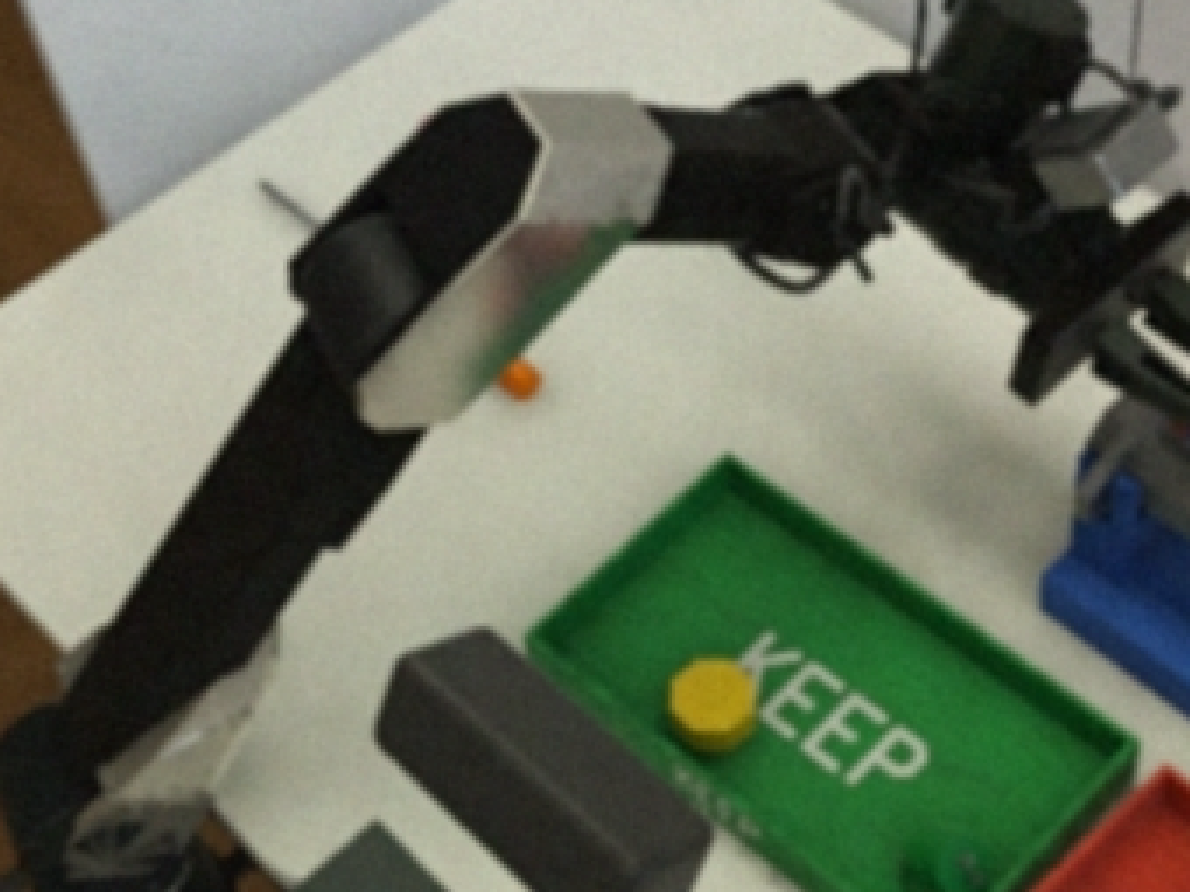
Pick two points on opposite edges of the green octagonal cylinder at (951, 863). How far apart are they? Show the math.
Physical size ≈ 3.7 cm
Opposite edges: (906, 848), (989, 876)
Size in pixels = √((989 − 906)² + (876 − 848)²) = 88 px
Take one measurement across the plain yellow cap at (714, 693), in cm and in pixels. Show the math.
Physical size ≈ 4.0 cm
Opposite edges: (714, 662), (714, 747)
Size in pixels = 747 − 662 = 85 px
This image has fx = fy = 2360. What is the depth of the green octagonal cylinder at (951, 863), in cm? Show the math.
Depth = focal length × physical size / size in pixels = 2360 × 3.7 / 88 = 99.2 cm
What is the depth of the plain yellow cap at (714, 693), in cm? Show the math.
Depth = focal length × physical size / size in pixels = 2360 × 4.0 / 85 = 111.1 cm
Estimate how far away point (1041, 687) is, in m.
1.08
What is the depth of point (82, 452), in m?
1.26
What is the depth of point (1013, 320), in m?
1.25
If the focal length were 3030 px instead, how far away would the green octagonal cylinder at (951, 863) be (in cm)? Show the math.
Depth = focal length × physical size / size in pixels = 3030 × 3.7 / 88 = 127.4 cm
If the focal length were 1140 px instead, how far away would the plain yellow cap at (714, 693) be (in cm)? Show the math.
Depth = focal length × physical size / size in pixels = 1140 × 4.0 / 85 = 53.6 cm
